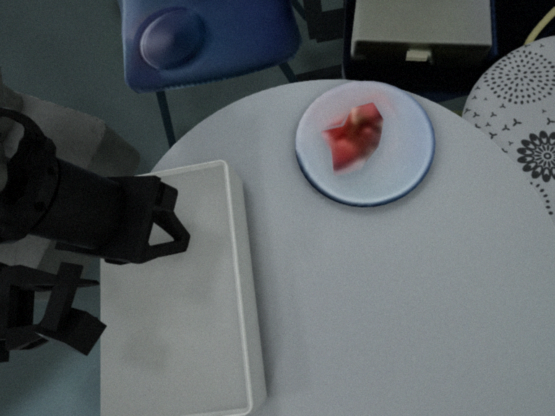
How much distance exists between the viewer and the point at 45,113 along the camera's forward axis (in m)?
1.044

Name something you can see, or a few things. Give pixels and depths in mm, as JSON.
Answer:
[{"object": "red chunk", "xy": [360, 144], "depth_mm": 436}, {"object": "wire chair", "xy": [540, 23], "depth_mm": 683}]

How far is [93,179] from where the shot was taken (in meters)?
0.280

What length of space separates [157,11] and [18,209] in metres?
0.813

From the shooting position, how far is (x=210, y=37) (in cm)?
86.3

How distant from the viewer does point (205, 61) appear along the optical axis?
852 millimetres

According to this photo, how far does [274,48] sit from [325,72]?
0.337 m

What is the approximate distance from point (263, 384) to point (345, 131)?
290 mm

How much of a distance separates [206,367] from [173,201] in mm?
162

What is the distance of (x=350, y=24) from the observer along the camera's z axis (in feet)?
2.591

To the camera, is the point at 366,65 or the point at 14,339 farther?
the point at 366,65

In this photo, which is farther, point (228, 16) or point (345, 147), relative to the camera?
point (228, 16)

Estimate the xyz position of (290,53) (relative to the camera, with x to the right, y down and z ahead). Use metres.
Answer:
(0.028, -0.327, 0.811)

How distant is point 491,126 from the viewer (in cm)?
62.4

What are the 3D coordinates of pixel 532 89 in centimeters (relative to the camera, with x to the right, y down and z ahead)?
(41.7, -19.3, 62.8)

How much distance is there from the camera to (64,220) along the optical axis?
260 mm

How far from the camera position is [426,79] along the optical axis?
0.730 meters

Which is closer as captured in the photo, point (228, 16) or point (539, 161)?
point (539, 161)
